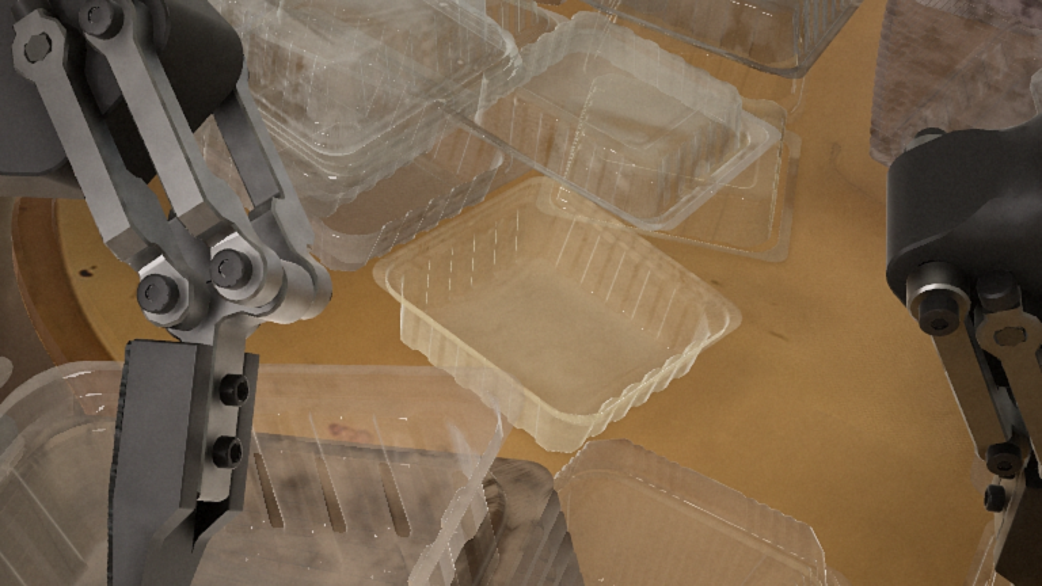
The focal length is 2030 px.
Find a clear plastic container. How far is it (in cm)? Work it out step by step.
Pixel: (533, 314)
Endpoints: (441, 226), (659, 390)
Apparent span = √((659 - 441)² + (390 - 226)²) = 273 px
Actual span ≈ 10.0 cm
Depth = focal length · actual span / apparent span = 2030 · 10.0 / 273 = 74.4 cm
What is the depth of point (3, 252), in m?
1.022
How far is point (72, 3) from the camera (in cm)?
33.1
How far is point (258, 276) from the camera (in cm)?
31.3
